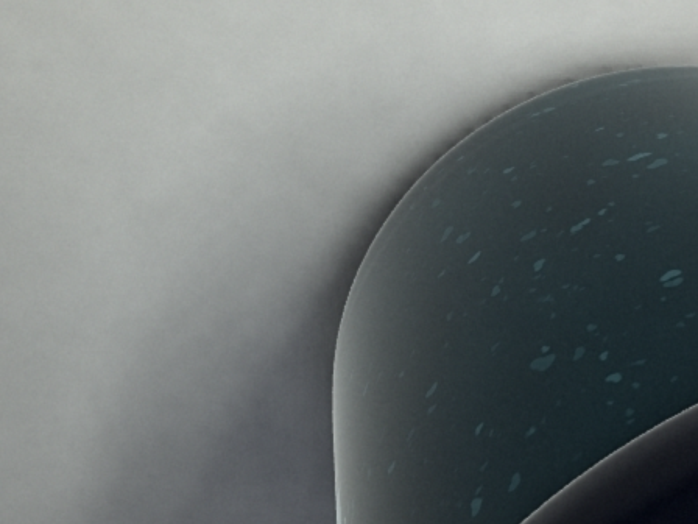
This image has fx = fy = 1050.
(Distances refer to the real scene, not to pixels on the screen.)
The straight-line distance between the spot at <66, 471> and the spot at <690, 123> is 11.2 cm.
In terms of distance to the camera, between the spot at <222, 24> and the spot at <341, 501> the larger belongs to the spot at <222, 24>.
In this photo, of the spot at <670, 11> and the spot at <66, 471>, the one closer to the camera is the spot at <670, 11>.
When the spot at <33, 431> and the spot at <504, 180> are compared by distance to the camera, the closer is the spot at <504, 180>.
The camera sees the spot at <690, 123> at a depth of 11.6 cm.
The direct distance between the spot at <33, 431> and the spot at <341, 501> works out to 6.8 cm.
